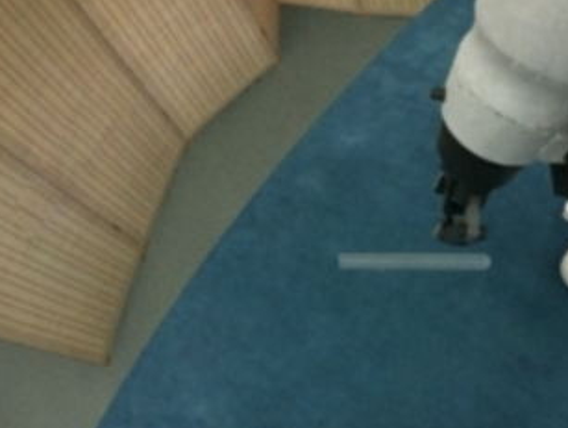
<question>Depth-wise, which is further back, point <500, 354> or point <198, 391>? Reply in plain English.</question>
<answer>Farther: point <198, 391></answer>
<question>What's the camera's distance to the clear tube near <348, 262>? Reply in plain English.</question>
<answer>558 mm or so.</answer>
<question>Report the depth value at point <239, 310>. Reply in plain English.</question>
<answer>605 mm.</answer>
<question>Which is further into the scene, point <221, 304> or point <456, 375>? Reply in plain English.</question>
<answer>That would be point <221, 304>.</answer>
